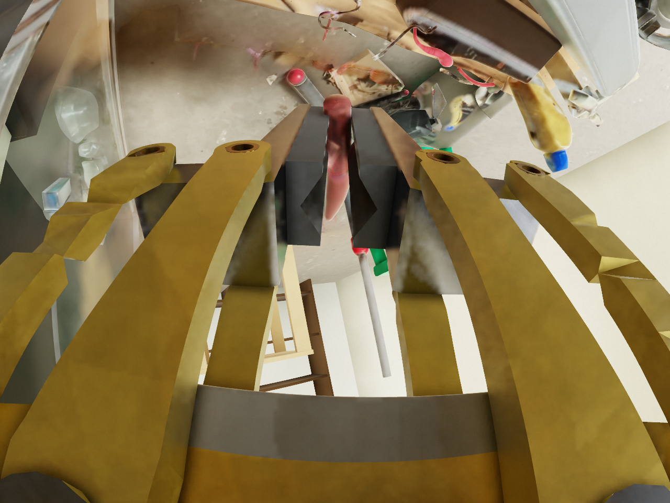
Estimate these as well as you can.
point 365,163 vs the yellow bottle at 543,110 nearer	point 365,163
deeper of the whitish irregular component at 569,83 and point 187,52	point 187,52
range to point 300,35	28 inches
